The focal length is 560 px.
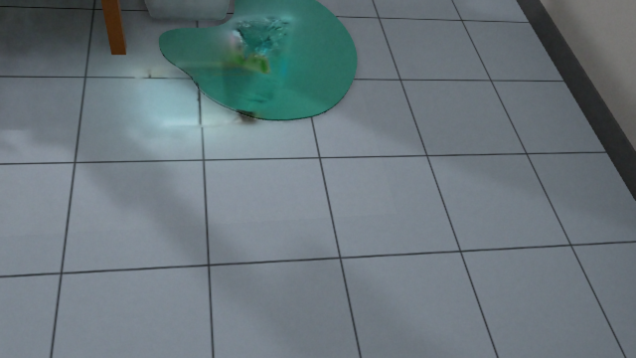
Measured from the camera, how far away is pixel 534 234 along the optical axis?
1.422 m

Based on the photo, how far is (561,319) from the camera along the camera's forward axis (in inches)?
50.56

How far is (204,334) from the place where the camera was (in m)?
1.147

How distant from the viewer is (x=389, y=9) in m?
1.922

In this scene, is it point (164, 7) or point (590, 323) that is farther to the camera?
point (164, 7)

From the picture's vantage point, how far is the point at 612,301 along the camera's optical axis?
4.372ft

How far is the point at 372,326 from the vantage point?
1.209 meters

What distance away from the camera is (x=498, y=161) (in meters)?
1.559

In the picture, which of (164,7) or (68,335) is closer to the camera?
(68,335)

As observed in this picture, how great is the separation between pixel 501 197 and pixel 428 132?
0.270 meters

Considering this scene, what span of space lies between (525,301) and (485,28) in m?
1.029

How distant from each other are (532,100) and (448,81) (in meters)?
0.266

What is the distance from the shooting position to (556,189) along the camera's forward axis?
152.5cm

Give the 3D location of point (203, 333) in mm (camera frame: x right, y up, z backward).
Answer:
(-235, -317, -1148)

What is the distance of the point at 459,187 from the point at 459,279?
27.7cm

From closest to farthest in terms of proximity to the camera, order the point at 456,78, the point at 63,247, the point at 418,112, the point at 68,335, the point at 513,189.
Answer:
1. the point at 68,335
2. the point at 63,247
3. the point at 513,189
4. the point at 418,112
5. the point at 456,78

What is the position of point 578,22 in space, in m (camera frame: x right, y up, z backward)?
(0.815, 0.489, -1.750)

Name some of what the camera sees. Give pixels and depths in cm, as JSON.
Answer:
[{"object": "green floor mat", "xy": [257, 72], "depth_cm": 163.3}]
